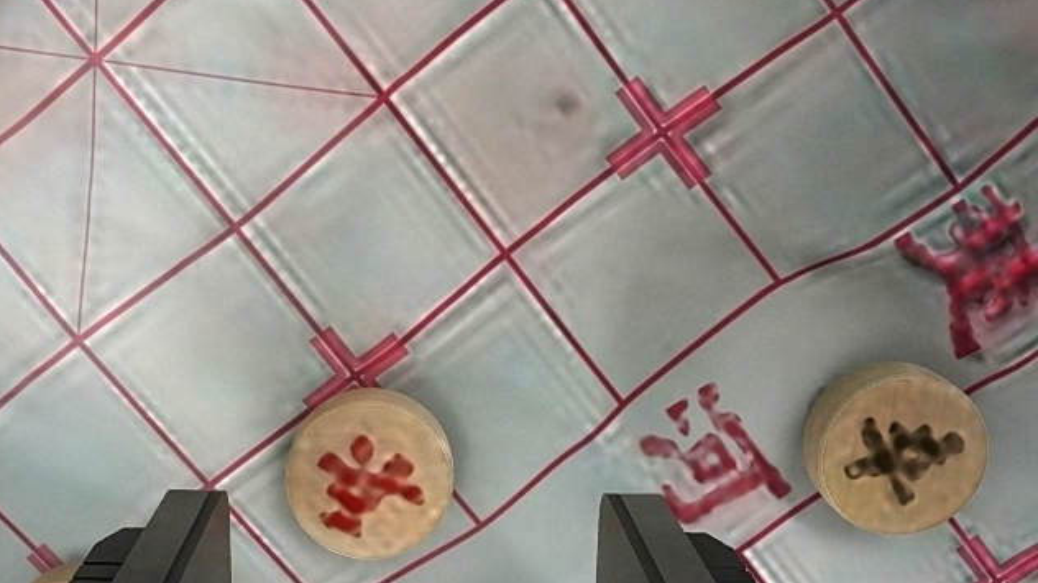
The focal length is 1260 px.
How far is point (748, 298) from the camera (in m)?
0.187
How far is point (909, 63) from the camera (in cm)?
17.8
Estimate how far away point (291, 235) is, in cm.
18.4
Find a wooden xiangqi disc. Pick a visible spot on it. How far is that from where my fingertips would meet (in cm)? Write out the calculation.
Where the fingertips would meet: pixel (413, 580), depth ≈ 15.2 cm
Wooden xiangqi disc: pixel (895, 483), depth ≈ 18.2 cm
Ahead = object depth - fingertip depth = 18.2 - 15.2 = 3.0 cm
Right of the fingertips ≈ 7.0 cm
Down from the fingertips ≈ -0.9 cm
Total distance = sqrt(ahead^2 + right^2 + down^2) = sqrt(3.0^2 + 7.0^2 + (-0.9)^2) = 7.7 cm
